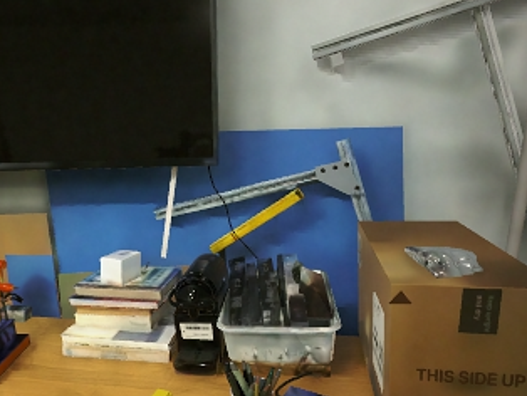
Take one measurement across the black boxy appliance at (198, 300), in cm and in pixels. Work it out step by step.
Real span ≈ 27.8 cm
Endpoints: (198, 257), (198, 375)
Span in pixels = 375 - 257 = 118 px
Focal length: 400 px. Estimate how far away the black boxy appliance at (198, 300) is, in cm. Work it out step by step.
Depth = focal length × real span / span in pixels = 400 × 27.8 / 118 = 94.2 cm
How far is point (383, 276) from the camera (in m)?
0.659
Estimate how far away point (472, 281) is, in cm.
58.8
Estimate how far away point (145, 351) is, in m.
0.958
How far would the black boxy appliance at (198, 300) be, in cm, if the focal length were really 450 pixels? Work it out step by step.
Depth = focal length × real span / span in pixels = 450 × 27.8 / 118 = 106.0 cm
